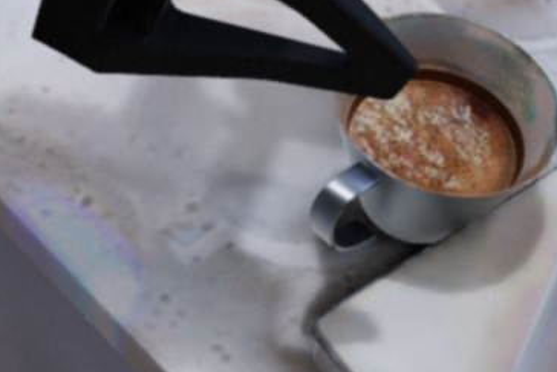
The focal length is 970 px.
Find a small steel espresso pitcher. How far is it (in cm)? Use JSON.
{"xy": [456, 143], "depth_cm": 31.7}
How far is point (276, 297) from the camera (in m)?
0.309
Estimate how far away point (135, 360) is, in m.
0.302
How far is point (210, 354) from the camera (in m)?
0.294
